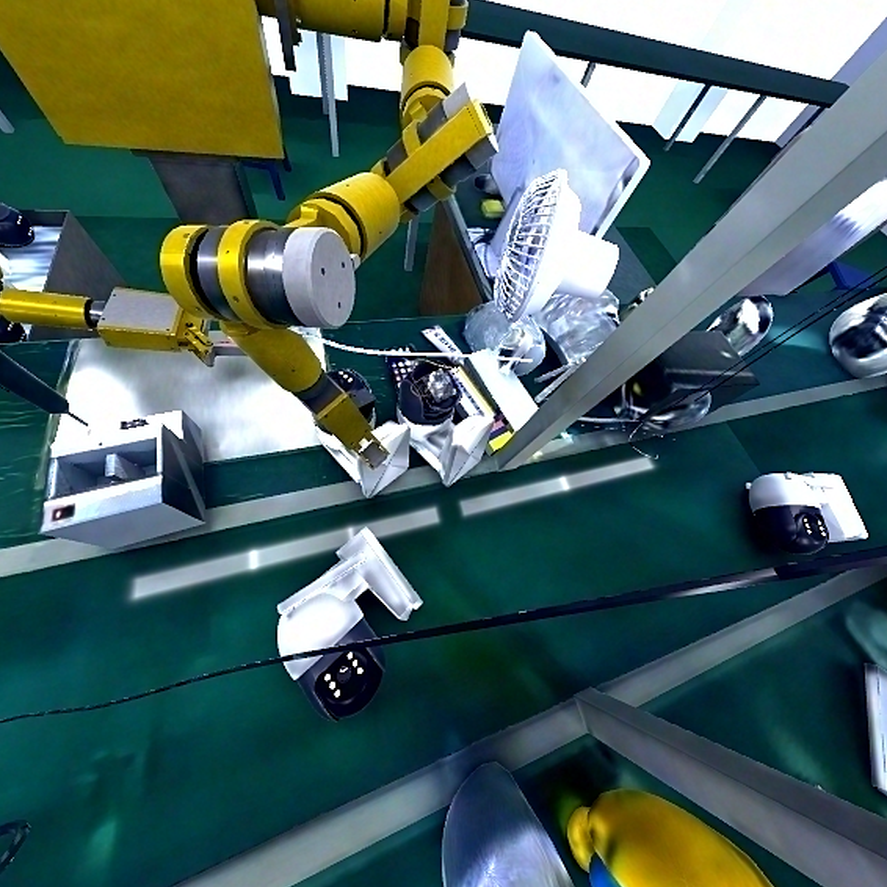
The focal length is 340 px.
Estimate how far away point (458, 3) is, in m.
0.50
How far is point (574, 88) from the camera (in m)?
0.75
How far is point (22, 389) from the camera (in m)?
0.46
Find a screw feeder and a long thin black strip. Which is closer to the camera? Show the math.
Screw feeder: pixel (104, 495), depth ≈ 44.1 cm
Long thin black strip: pixel (870, 558), depth ≈ 3.0 cm
Depths: 3.0 < 44.1
Closer: long thin black strip
